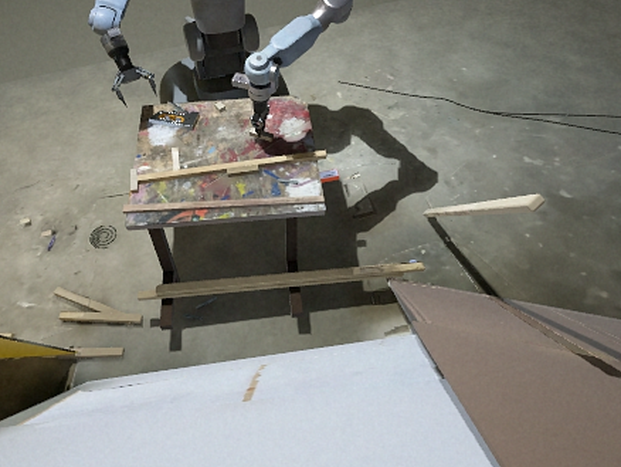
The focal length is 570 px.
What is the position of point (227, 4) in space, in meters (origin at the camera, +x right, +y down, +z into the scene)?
(-0.289, -0.793, 1.937)

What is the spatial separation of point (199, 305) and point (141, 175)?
566 millimetres

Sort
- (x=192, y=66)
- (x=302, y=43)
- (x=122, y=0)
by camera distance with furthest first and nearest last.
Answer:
(x=192, y=66)
(x=122, y=0)
(x=302, y=43)

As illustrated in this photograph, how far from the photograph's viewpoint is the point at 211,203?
185.4cm

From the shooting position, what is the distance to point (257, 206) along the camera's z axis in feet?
6.115

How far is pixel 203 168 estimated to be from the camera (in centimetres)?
193.0

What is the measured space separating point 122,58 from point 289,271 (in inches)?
37.34

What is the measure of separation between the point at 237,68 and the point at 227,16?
406 mm

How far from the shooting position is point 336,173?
2.513 meters

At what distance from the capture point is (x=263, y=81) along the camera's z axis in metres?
1.741

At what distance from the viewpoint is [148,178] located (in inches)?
74.83

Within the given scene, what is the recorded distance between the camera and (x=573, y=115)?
2717 mm

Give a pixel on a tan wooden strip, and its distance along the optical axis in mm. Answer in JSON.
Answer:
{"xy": [237, 168], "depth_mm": 1934}

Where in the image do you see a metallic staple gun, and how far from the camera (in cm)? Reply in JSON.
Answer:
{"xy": [185, 119], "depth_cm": 205.6}

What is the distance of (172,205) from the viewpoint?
1.847m

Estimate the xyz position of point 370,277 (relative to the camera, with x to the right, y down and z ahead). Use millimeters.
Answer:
(225, 163, 2118)

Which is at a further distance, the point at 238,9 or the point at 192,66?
the point at 192,66

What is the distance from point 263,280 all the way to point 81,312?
70.2 cm

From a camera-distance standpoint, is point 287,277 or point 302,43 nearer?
point 302,43

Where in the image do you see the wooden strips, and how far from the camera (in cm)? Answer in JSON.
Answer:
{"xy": [272, 278], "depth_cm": 205.4}

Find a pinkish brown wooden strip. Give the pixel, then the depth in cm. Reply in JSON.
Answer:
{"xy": [143, 207], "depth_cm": 183.9}
